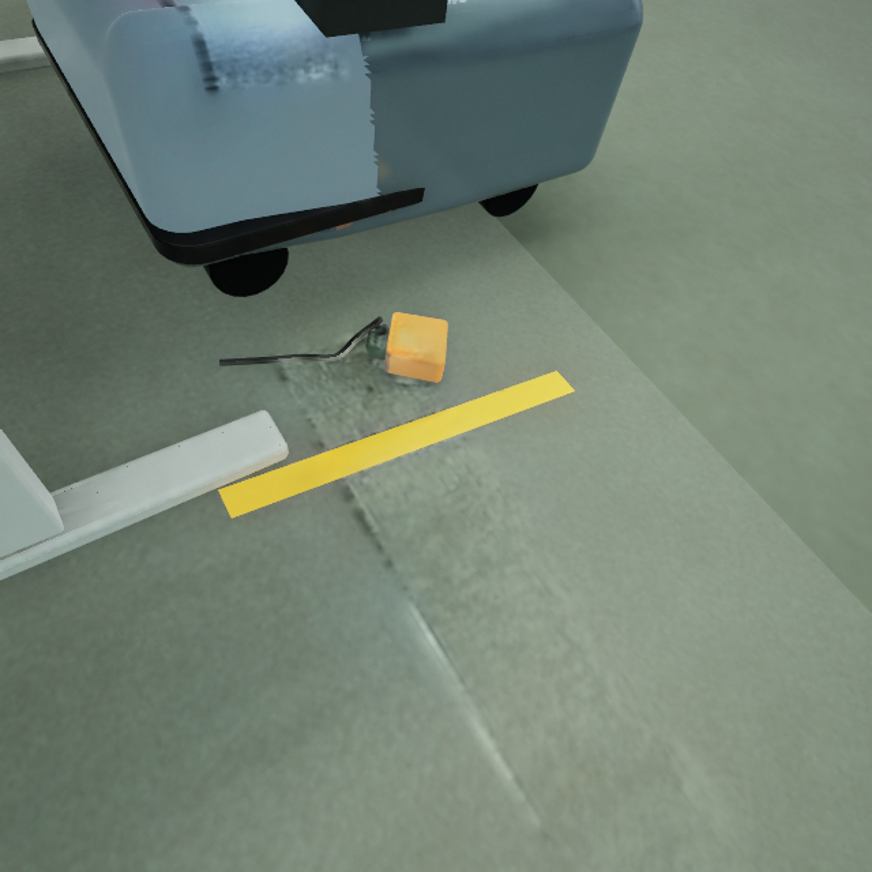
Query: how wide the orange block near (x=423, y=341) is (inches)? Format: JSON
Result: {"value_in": 5}
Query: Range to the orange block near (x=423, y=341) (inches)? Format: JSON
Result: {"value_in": 36}
